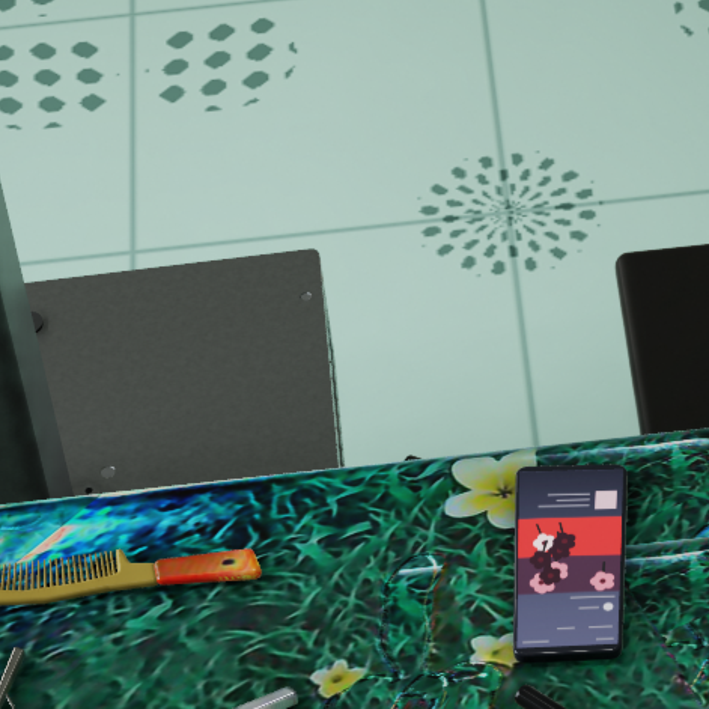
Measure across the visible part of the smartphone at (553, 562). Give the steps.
Actual size ≈ 7.3 cm
Endpoints: (515, 562), (624, 564)
Size in pixels = √((624 - 515)² + (564 - 562)²) = 109 px
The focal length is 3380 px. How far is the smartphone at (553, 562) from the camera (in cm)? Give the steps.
Depth = focal length · actual size / size in pixels = 3380 · 7.3 / 109 = 226.4 cm
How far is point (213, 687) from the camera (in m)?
2.187
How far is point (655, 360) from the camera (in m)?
2.770
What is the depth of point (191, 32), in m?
3.840
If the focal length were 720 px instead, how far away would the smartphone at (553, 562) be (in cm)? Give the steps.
Depth = focal length · actual size / size in pixels = 720 · 7.3 / 109 = 48.2 cm
